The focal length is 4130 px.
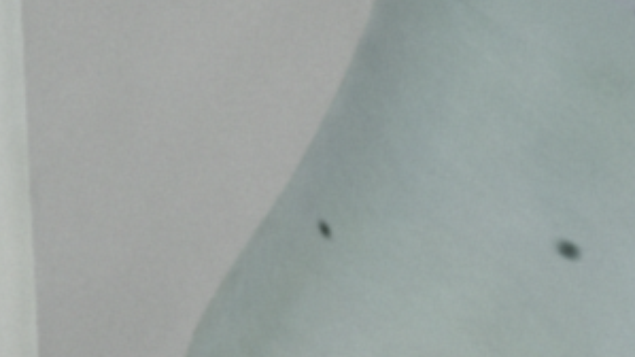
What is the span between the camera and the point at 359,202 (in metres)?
1.117

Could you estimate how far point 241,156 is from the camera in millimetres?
2399

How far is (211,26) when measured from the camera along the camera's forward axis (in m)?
2.434

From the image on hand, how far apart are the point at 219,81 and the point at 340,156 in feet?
4.285

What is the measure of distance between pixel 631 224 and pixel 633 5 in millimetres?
95

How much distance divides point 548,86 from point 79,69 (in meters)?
1.415

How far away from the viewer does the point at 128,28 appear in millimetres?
2431

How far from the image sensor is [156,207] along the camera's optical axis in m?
2.383

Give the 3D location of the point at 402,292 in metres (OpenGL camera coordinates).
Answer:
(0.023, -0.031, -1.134)

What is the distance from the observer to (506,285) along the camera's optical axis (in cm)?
110.2

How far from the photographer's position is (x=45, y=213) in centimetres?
237.8

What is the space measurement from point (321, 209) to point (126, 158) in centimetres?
126.1

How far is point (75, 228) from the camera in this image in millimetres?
2375

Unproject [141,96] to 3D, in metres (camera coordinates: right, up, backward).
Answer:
(-0.103, 0.048, -2.412)

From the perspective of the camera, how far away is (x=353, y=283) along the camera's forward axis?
1147 millimetres

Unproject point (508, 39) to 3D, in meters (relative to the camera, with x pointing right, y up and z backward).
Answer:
(0.047, 0.034, -1.010)
